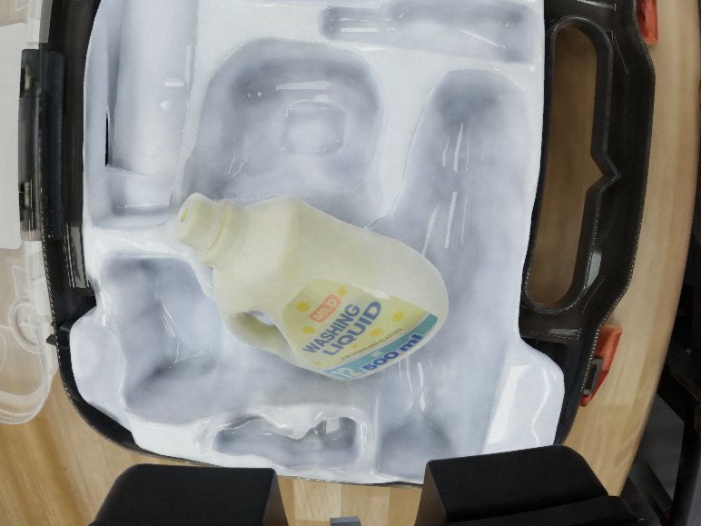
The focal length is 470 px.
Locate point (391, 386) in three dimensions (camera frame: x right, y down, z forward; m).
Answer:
(0.018, 0.053, 0.199)

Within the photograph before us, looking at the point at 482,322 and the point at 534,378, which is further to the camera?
the point at 482,322

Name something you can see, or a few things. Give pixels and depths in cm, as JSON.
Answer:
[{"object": "pale yellow bottle", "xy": [306, 287], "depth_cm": 13.2}]

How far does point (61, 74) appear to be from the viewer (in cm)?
16.0

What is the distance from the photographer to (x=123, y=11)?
0.16m

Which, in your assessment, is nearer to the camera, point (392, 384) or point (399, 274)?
point (399, 274)

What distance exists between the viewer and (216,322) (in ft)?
0.67

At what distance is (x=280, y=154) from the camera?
0.17 metres

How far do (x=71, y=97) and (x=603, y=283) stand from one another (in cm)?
23.5

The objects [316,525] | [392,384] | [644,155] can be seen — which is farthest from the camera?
[316,525]

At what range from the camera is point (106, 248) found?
6.35 inches

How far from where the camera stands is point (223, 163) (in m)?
0.17

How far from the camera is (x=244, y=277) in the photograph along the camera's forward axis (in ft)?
0.42

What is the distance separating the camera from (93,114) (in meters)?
0.15

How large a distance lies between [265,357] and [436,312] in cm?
8.2

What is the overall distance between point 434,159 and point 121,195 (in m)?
0.12

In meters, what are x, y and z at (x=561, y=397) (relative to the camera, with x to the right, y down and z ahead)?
(0.082, 0.051, 0.166)

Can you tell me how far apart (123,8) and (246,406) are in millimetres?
168
